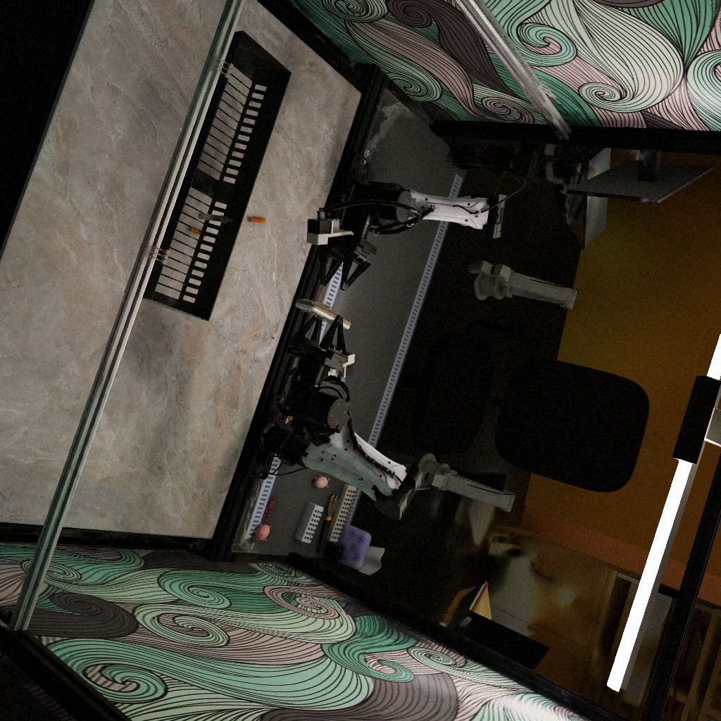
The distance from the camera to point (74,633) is 4.0 ft.
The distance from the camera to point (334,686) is 4.4 ft.
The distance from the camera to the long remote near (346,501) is 7.3 ft.
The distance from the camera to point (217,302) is 5.6 ft.
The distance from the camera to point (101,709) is 3.1 ft.
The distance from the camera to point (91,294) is 4.9 ft.
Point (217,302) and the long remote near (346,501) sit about 2.5 ft from each other.
